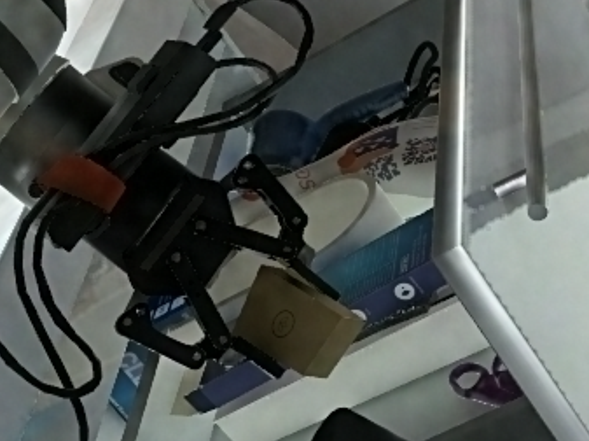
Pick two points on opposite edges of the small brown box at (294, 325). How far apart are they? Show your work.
Real size ≈ 5.0 cm
Edge pixels: (274, 359), (315, 290)
Size in the image = √((315 - 274)² + (359 - 290)²) = 80 px
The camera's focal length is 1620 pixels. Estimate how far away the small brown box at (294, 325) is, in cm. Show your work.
Distance from the camera = focal length × real size / size in the image = 1620 × 5.0 / 80 = 101.2 cm
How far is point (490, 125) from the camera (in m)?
1.035
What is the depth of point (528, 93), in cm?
104.5
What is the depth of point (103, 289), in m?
1.197
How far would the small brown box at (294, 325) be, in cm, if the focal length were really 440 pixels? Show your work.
Distance from the camera = focal length × real size / size in the image = 440 × 5.0 / 80 = 27.5 cm
